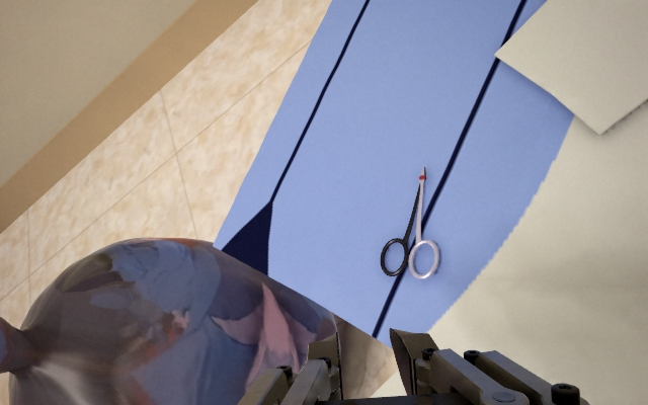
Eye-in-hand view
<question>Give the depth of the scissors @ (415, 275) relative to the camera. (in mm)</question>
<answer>Close to 310 millimeters.</answer>
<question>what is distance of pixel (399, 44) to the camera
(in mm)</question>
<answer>The depth is 390 millimeters.</answer>
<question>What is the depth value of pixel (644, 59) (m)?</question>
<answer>0.288 meters or so.</answer>
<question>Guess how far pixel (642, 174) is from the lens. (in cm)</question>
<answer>I'd estimate 27.7 centimeters.</answer>
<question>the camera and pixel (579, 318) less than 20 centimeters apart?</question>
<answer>Nope.</answer>
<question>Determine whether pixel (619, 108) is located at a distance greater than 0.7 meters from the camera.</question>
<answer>Nope.</answer>
